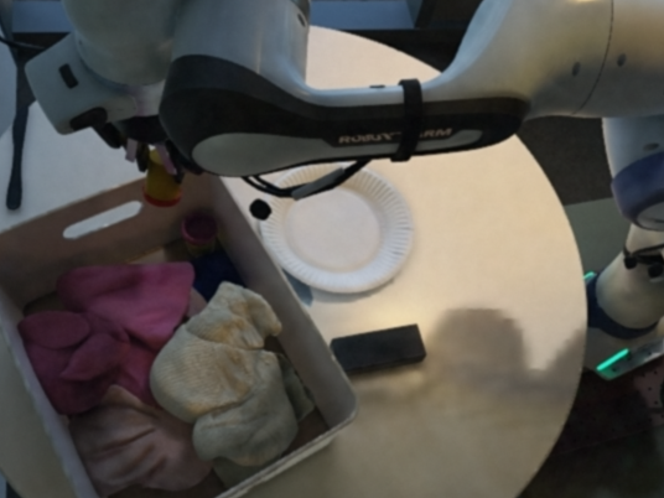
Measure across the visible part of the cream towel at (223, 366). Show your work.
Real span ≈ 18.8 cm
Edge pixels: (188, 320), (286, 449)
Apparent span = √((286 − 188)² + (449 − 320)²) = 162 px
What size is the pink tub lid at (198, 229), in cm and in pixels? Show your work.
Real span ≈ 4.8 cm
Edge pixels: (180, 229), (217, 229)
Apparent span = 217 − 180 = 37 px
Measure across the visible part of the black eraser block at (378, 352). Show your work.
Real span ≈ 5.3 cm
Edge pixels: (374, 330), (381, 369)
Apparent span = √((381 − 374)² + (369 − 330)²) = 40 px
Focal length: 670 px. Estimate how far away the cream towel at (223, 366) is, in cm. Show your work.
Depth = focal length × real span ÷ apparent span = 670 × 18.8 ÷ 162 = 77.8 cm
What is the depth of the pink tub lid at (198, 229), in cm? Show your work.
Depth = focal length × real span ÷ apparent span = 670 × 4.8 ÷ 37 = 86.9 cm
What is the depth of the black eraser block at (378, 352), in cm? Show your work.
Depth = focal length × real span ÷ apparent span = 670 × 5.3 ÷ 40 = 88.8 cm
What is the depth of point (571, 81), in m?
0.49
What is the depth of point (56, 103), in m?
0.53
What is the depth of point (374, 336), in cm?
90.9
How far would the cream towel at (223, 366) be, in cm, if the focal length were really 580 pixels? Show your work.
Depth = focal length × real span ÷ apparent span = 580 × 18.8 ÷ 162 = 67.3 cm
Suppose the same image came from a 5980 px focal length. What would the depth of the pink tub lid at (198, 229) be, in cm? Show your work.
Depth = focal length × real span ÷ apparent span = 5980 × 4.8 ÷ 37 = 775.8 cm
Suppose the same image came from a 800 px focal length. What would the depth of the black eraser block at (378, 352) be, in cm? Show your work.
Depth = focal length × real span ÷ apparent span = 800 × 5.3 ÷ 40 = 106.0 cm
